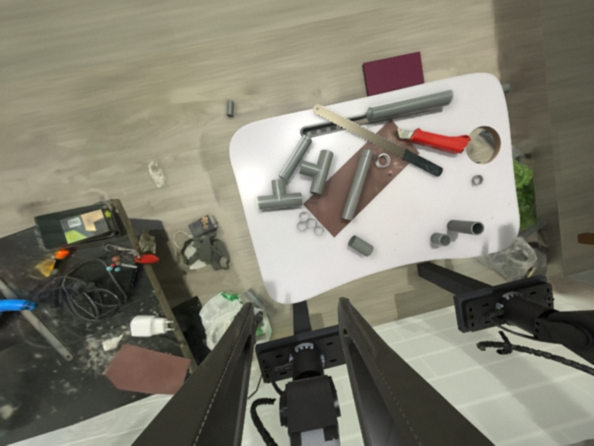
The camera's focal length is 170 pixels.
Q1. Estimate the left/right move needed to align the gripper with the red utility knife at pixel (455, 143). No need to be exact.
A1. right by 0.33 metres

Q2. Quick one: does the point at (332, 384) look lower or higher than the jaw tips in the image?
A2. lower

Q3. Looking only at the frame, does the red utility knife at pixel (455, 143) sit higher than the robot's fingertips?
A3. yes

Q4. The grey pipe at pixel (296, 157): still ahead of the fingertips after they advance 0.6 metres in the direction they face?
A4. no

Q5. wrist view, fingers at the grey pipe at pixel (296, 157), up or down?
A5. up

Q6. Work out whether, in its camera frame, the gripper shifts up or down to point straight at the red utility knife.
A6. up

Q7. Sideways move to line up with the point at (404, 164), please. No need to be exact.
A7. right by 0.24 metres

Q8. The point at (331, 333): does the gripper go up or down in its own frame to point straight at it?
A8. down

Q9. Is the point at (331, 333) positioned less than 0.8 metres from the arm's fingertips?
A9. yes

